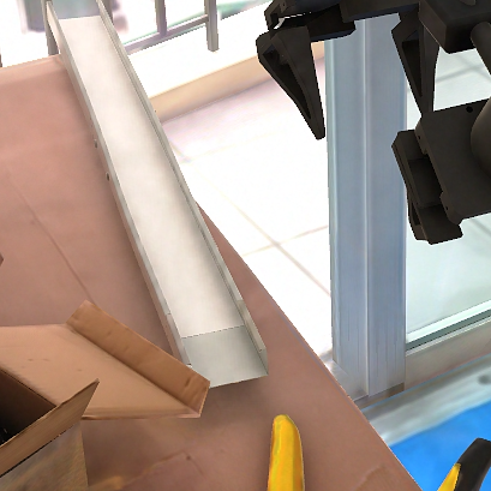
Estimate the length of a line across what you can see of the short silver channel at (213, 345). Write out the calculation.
True size ≈ 5.3 cm
Opposite edges: (174, 354), (260, 336)
Apparent size = √((260 − 174)² + (354 − 336)²) = 88 px
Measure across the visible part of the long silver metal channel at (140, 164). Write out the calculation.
True size ≈ 5.3 cm
Opposite edges: (107, 178), (173, 152)
Apparent size = √((173 − 107)² + (178 − 152)²) = 71 px
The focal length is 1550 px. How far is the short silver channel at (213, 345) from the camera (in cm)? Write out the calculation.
Distance from the camera = focal length × true size ÷ apparent size = 1550 × 5.3 ÷ 88 = 93.4 cm
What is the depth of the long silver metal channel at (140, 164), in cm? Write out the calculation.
Distance from the camera = focal length × true size ÷ apparent size = 1550 × 5.3 ÷ 71 = 115.7 cm
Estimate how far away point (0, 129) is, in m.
1.255
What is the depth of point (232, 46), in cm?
285.6
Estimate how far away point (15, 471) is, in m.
0.774
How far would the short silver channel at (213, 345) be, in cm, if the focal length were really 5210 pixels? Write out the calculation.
Distance from the camera = focal length × true size ÷ apparent size = 5210 × 5.3 ÷ 88 = 313.8 cm
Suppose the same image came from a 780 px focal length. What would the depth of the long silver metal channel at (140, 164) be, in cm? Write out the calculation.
Distance from the camera = focal length × true size ÷ apparent size = 780 × 5.3 ÷ 71 = 58.2 cm
